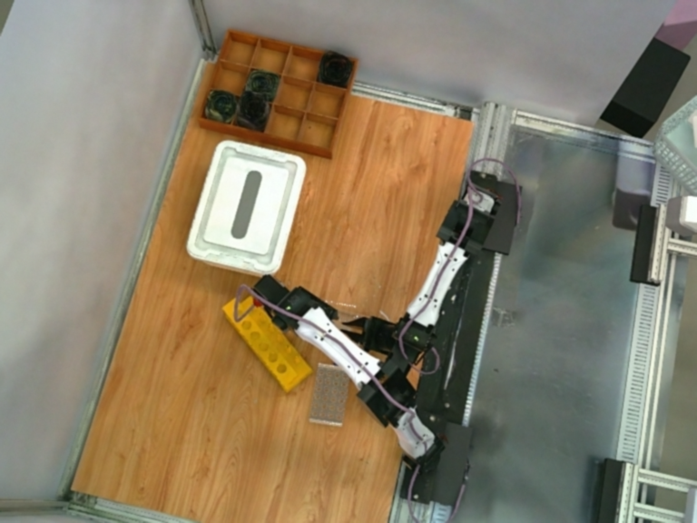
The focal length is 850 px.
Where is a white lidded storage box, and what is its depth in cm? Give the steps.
Location: (246, 200)
Edges: (230, 265), (262, 148)
Size in the image = √((262 − 230)² + (265 − 148)²) = 121 px
Actual size ≈ 29.0 cm
Depth = focal length × actual size / size in the image = 850 × 29.0 / 121 = 203.7 cm
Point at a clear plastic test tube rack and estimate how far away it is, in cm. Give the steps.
Location: (337, 370)
Edges: (325, 423), (334, 366)
Size in the image = √((334 − 325)² + (423 − 366)²) = 58 px
Actual size ≈ 13.3 cm
Depth = focal length × actual size / size in the image = 850 × 13.3 / 58 = 194.9 cm
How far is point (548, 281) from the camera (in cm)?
206.9
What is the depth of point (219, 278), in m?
2.054
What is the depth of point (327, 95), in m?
2.186
